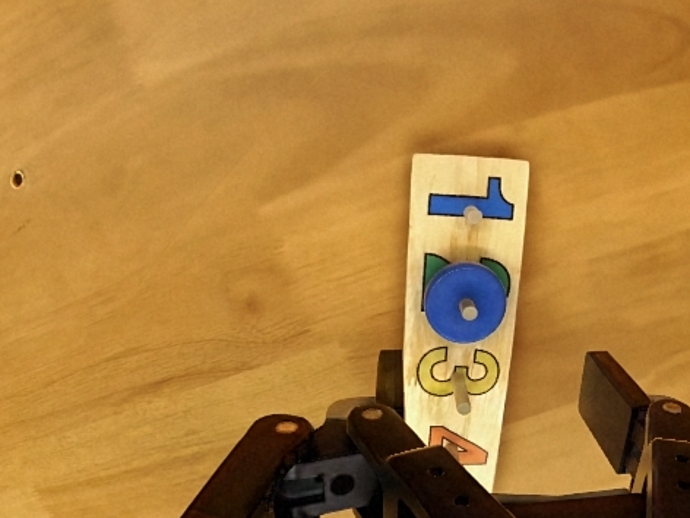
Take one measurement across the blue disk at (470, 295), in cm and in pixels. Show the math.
Physical span ≈ 3.8 cm
Endpoints: (435, 331), (493, 273)
Apparent span = √((493 − 435)² + (331 − 273)²) = 82 px
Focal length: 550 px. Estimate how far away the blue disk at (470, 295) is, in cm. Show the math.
Depth = focal length × physical span ÷ apparent span = 550 × 3.8 ÷ 82 = 25.5 cm
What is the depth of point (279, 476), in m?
0.101
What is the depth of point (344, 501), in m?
0.118
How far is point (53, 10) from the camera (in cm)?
20.6
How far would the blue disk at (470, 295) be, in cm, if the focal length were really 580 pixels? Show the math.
Depth = focal length × physical span ÷ apparent span = 580 × 3.8 ÷ 82 = 26.9 cm
